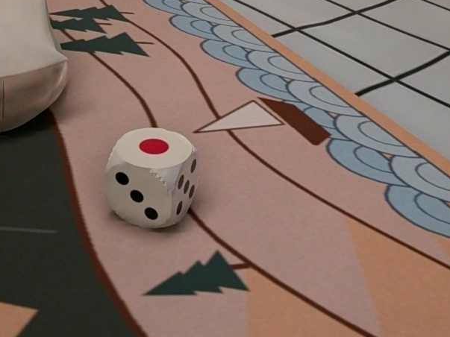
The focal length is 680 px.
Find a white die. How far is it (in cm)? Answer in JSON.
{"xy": [148, 171], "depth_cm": 14.6}
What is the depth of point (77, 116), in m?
0.194
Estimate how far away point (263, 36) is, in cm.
25.3
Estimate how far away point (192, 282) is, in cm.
14.2
